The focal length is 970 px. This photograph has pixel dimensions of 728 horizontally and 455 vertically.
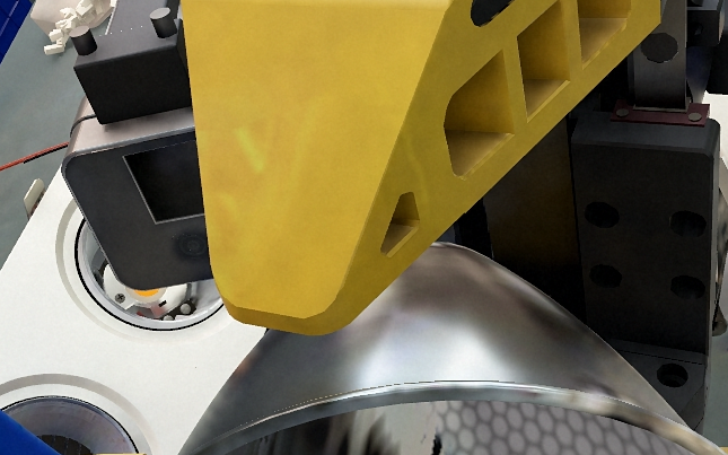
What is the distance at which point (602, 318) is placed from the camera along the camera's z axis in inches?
7.79

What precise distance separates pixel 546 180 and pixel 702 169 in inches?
1.17

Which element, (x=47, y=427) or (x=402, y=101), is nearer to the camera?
(x=402, y=101)

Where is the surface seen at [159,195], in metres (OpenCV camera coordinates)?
(-0.046, -0.007, 0.216)

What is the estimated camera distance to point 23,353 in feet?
1.612

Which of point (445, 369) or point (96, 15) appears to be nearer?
point (445, 369)

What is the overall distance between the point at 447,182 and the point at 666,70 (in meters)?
0.077

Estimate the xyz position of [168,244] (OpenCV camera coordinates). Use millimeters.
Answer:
(-43, 4, 210)

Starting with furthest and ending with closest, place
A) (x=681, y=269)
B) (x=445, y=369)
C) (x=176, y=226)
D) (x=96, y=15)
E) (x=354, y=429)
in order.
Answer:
(x=96, y=15)
(x=176, y=226)
(x=681, y=269)
(x=354, y=429)
(x=445, y=369)

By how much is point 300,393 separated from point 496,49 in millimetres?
41

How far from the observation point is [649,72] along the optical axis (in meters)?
0.166

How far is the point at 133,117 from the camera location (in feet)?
0.642

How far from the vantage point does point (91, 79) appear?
0.189 m

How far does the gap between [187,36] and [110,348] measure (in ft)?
1.397

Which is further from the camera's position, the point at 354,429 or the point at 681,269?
the point at 681,269

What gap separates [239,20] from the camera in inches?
4.09

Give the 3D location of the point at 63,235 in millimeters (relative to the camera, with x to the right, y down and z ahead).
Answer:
(-167, 4, 532)

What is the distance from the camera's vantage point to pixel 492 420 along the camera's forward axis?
15.3cm

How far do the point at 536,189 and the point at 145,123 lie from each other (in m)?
0.079

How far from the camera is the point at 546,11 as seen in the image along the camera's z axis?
0.358 feet

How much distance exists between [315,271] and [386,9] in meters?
0.027

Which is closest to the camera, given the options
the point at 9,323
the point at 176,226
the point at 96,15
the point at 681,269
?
the point at 681,269

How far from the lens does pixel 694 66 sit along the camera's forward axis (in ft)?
0.583
